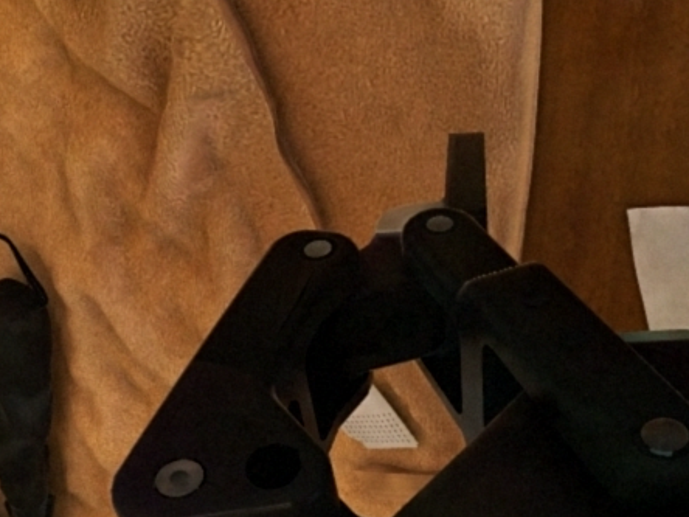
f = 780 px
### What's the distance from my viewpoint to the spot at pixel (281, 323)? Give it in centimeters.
It's roughly 10 cm from the lens.

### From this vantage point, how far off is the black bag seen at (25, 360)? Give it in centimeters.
Depth: 51 cm.

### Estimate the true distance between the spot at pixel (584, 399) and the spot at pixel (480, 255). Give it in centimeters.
I'd say 4 cm.

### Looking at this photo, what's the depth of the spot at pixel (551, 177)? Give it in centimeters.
Estimated at 40 cm.

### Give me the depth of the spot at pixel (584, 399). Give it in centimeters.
8 cm or so.

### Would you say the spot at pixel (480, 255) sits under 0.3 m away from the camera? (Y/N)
Y

